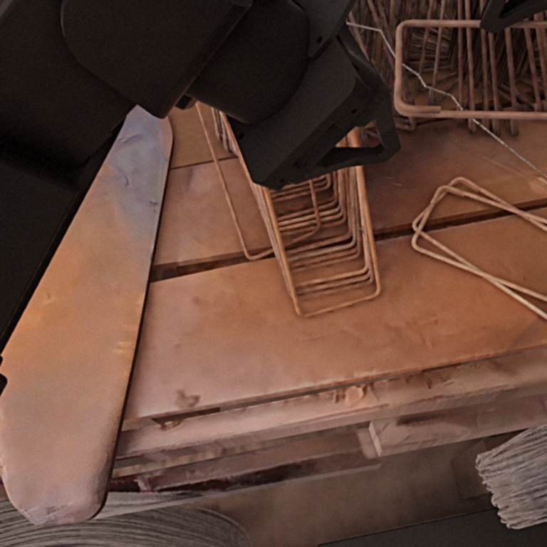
[INFO] camera depth of the spot at <105, 139>: 207 mm
[INFO] camera depth of the spot at <49, 458>: 510 mm
[INFO] camera depth of the spot at <61, 350>: 570 mm
[INFO] camera depth of the spot at <347, 212>: 610 mm
[INFO] camera depth of the spot at <228, 237>: 637 mm
